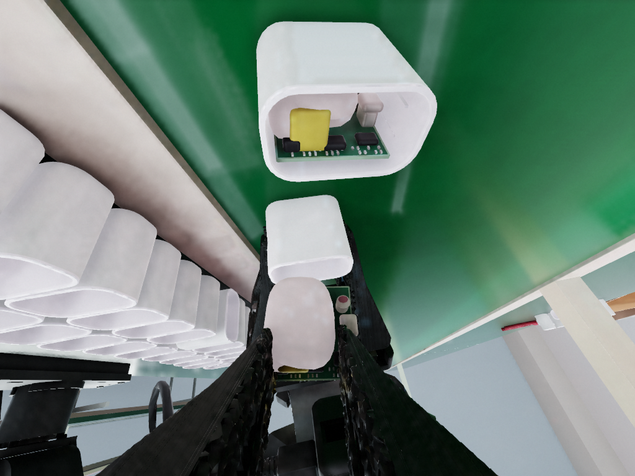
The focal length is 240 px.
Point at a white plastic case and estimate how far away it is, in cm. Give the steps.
Location: (318, 245)
Edge pixels: (267, 244), (346, 234)
Size in the image = sqrt((346 - 267)^2 + (244 - 234)^2) = 80 px
Actual size ≈ 4.2 cm
Depth = focal length * actual size / size in the image = 240 * 4.2 / 80 = 12.6 cm
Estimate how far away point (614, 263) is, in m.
0.357
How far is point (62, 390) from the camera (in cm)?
31.6
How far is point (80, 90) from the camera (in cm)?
7.5
